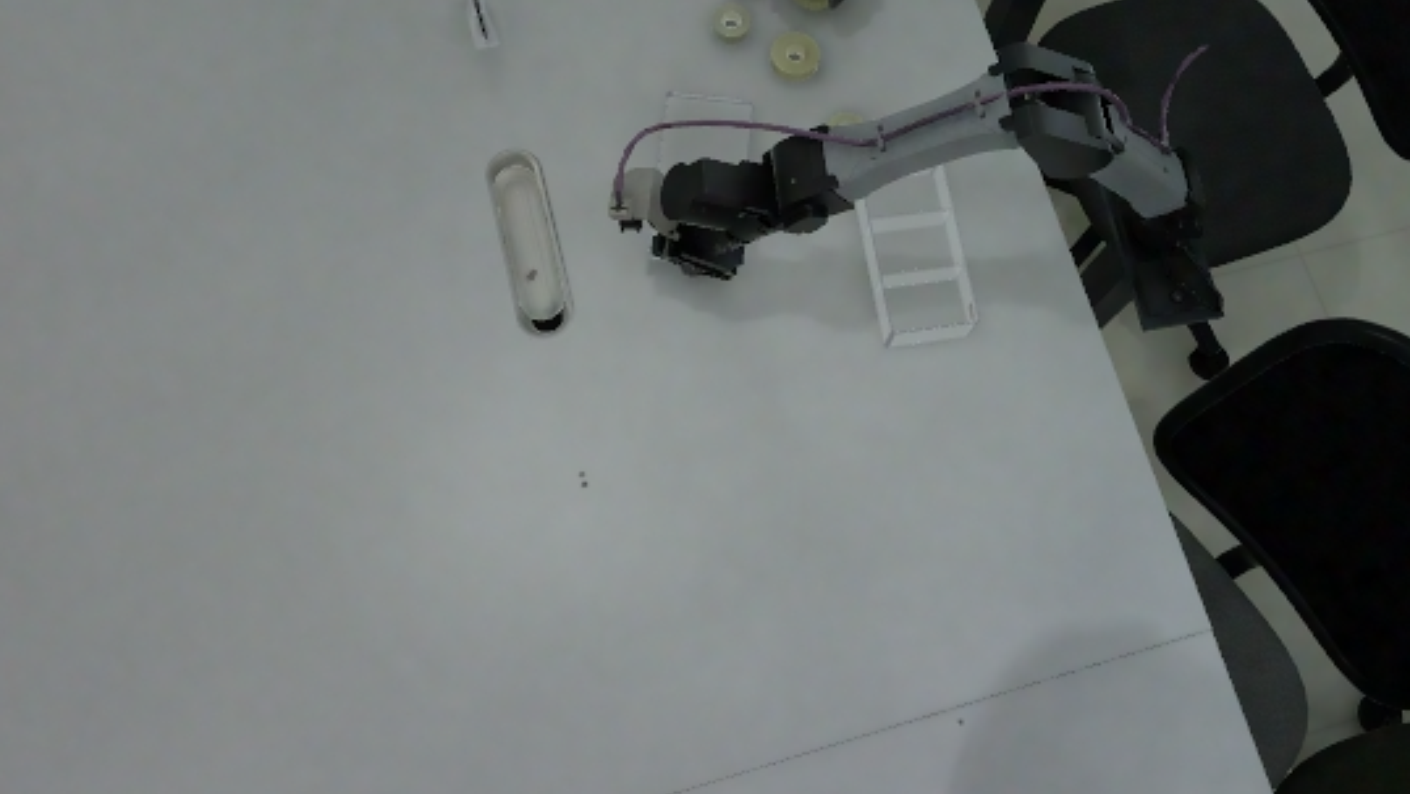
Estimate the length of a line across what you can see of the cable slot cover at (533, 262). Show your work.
Actual span ≈ 18.7 cm
Opposite edges: (512, 168), (546, 319)
Apparent span = √((546 - 512)² + (319 - 168)²) = 155 px
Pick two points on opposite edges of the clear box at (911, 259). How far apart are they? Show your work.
Actual span ≈ 11.0 cm
Opposite edges: (868, 270), (963, 248)
Apparent span = √((963 - 868)² + (270 - 248)²) = 98 px
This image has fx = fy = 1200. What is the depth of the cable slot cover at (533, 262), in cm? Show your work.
Distance from the camera = focal length · actual span / apparent span = 1200 · 18.7 / 155 = 144.8 cm
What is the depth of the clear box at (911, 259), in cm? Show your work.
Distance from the camera = focal length · actual span / apparent span = 1200 · 11.0 / 98 = 134.7 cm
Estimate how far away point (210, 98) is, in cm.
138.5
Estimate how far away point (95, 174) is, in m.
1.342
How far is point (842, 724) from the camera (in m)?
1.216
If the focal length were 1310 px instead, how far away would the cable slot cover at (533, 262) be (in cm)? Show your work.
Distance from the camera = focal length · actual span / apparent span = 1310 · 18.7 / 155 = 158.0 cm
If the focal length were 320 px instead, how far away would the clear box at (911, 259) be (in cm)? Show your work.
Distance from the camera = focal length · actual span / apparent span = 320 · 11.0 / 98 = 35.9 cm
